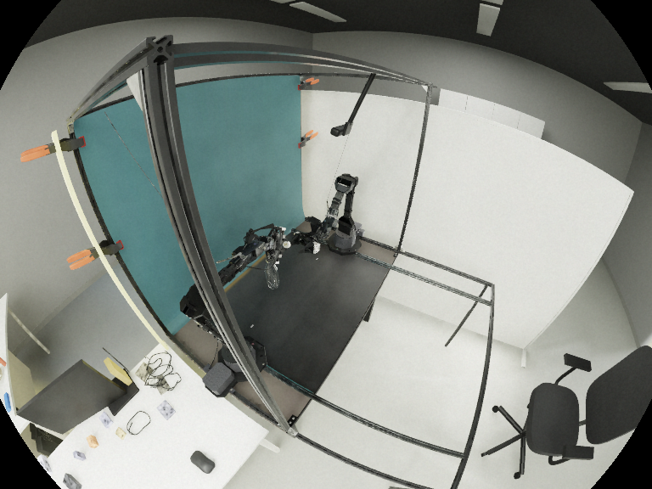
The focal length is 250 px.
Question: How far off is pixel [90, 194] from whoever took this picture?
Answer: 21.2 in

Question: Work out how far the monitor near [95, 393] is from the camera's viewpoint.
Answer: 22.0 in

Question: which is deeper the computer mouse near [201, 464] or pixel [209, 374]
Answer: pixel [209, 374]

